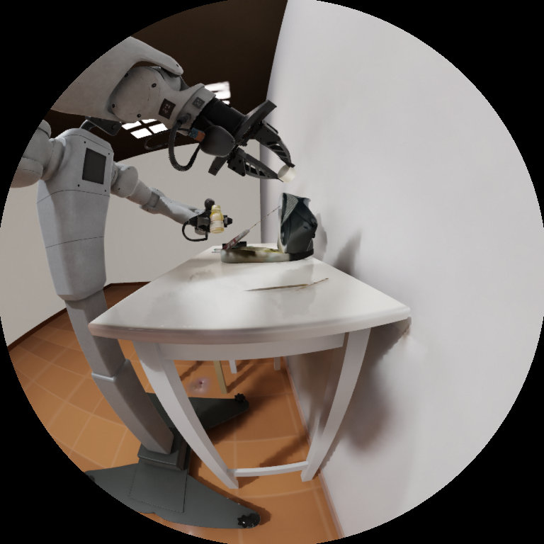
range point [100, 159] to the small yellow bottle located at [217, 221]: 393 millimeters
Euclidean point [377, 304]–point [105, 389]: 742 millimeters
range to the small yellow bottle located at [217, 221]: 503 millimeters
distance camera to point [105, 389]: 343 millimeters
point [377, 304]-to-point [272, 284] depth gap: 105 millimeters
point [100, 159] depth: 281 millimeters
